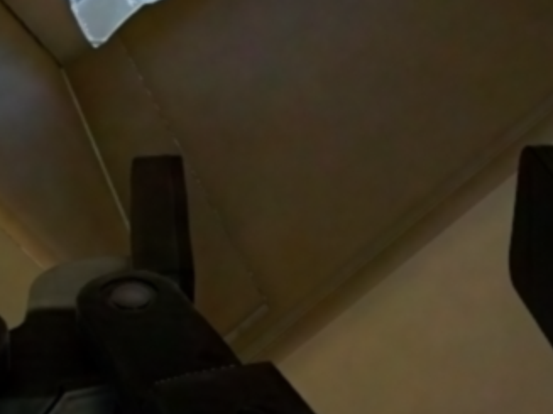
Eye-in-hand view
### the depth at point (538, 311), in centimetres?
16.6 centimetres

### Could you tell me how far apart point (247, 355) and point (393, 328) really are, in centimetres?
4.4 centimetres

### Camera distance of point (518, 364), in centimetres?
34.6 centimetres

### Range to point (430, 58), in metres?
0.401 metres

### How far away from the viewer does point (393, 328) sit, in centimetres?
35.2 centimetres

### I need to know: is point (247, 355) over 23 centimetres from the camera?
yes

